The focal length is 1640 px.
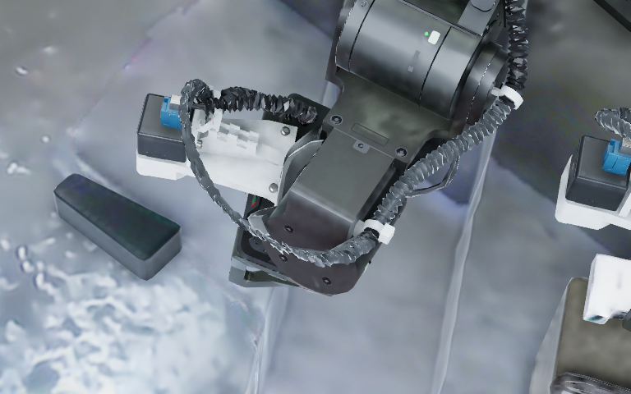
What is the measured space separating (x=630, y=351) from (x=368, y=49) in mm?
290

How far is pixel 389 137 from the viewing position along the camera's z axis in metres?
0.844

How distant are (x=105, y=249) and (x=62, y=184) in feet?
0.182

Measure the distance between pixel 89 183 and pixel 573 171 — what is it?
15.62 inches

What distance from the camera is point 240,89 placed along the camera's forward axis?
37.06 inches

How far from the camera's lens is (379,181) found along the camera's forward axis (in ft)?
2.713

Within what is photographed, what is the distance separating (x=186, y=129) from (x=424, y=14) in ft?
0.468

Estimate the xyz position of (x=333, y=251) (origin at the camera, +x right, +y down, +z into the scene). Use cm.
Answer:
(0.9, 2.7, 80.6)

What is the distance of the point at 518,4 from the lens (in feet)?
2.658

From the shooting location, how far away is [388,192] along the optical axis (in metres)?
0.852

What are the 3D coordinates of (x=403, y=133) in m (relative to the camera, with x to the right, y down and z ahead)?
(0.046, -0.033, 0.847)

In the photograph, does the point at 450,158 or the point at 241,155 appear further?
the point at 241,155

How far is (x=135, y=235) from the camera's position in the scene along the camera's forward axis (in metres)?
1.120

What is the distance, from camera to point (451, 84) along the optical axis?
81.3 centimetres

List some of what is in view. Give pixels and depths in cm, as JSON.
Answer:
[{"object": "small black box", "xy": [113, 230], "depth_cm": 112.1}]

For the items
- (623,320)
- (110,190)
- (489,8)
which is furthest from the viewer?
(110,190)

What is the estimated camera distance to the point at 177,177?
96.1 cm

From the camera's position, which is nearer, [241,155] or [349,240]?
[349,240]
